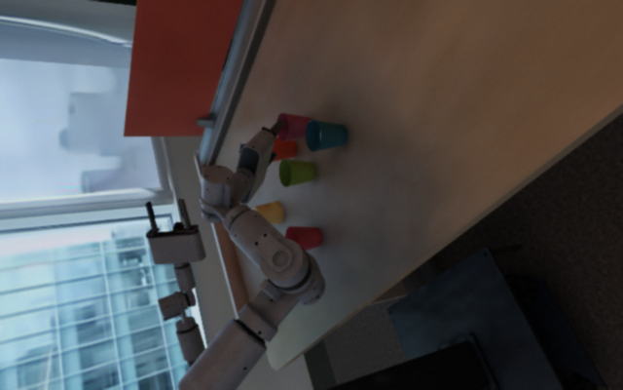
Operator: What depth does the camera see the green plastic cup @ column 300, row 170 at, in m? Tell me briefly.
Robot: The depth is 1.19 m.
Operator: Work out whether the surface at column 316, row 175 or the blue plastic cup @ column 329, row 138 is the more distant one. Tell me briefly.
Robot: The surface at column 316, row 175, by depth.
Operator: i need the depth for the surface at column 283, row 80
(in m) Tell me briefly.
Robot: That's 1.35 m.
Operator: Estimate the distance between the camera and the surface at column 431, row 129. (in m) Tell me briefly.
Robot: Roughly 0.84 m.
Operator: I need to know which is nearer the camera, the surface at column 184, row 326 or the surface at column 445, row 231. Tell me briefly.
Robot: Should be the surface at column 445, row 231.
